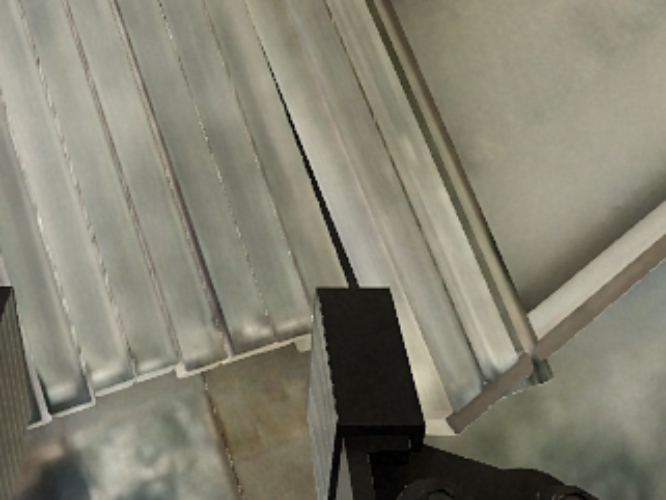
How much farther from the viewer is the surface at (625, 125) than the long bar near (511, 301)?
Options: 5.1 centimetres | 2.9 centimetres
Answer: 5.1 centimetres
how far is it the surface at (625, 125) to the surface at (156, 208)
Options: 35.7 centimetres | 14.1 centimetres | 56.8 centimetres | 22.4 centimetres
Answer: 14.1 centimetres
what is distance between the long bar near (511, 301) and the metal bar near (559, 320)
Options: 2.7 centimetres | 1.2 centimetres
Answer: 1.2 centimetres
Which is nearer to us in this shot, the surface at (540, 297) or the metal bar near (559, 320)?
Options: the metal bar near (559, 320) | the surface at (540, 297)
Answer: the metal bar near (559, 320)
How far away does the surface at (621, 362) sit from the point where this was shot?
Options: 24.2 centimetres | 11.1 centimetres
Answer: 24.2 centimetres
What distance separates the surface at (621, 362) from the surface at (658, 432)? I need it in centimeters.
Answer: 2.0 centimetres.
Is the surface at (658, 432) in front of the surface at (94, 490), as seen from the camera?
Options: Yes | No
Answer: No
